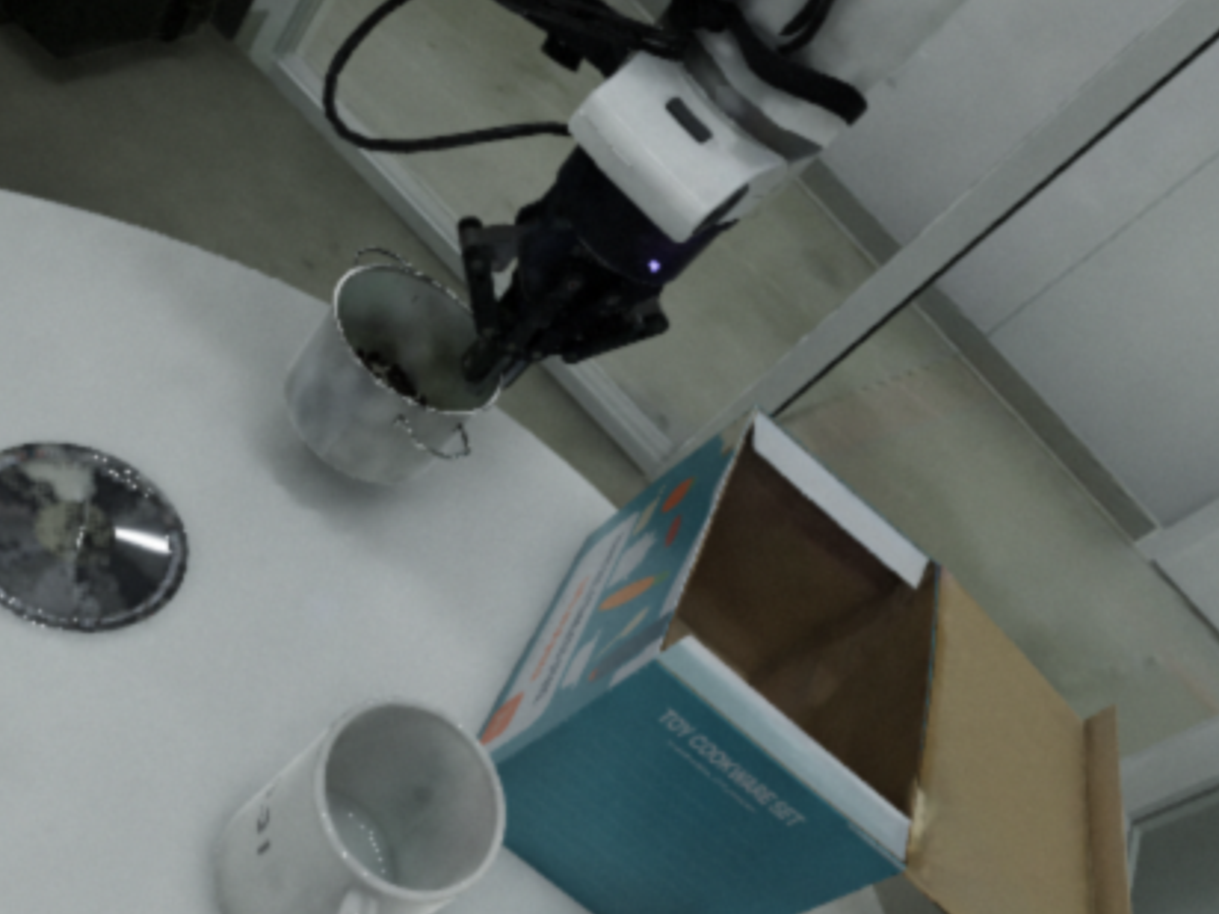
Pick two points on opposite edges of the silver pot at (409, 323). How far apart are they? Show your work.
Physical size ~ 11.3 cm
Edges: (343, 469), (449, 288)
Apparent size = sqrt((449 - 343)**2 + (469 - 288)**2) = 210 px
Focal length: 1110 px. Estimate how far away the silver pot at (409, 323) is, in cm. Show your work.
Depth = focal length * physical size / apparent size = 1110 * 11.3 / 210 = 59.7 cm
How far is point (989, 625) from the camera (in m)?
0.663
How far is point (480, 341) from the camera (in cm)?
57.5
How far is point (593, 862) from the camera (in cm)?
53.9
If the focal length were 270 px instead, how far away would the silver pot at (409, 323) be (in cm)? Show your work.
Depth = focal length * physical size / apparent size = 270 * 11.3 / 210 = 14.5 cm
